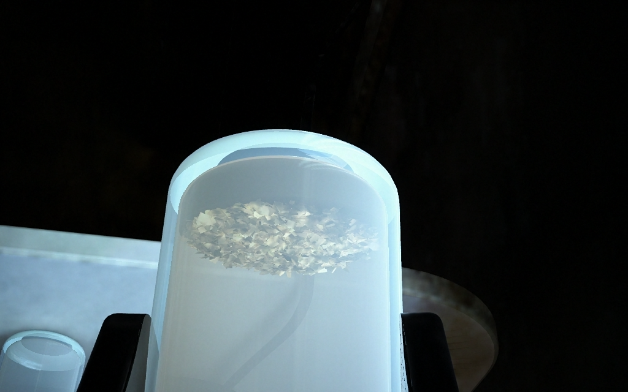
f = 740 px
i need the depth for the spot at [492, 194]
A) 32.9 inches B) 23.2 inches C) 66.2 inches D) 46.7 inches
B
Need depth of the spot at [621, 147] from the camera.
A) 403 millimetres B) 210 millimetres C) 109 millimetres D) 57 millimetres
A
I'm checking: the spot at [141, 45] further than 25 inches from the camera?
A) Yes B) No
A
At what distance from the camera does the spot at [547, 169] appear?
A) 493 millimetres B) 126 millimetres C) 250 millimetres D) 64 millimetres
A
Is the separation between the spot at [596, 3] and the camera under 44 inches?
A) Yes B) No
A
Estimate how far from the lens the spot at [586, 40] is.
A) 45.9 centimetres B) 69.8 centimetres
A
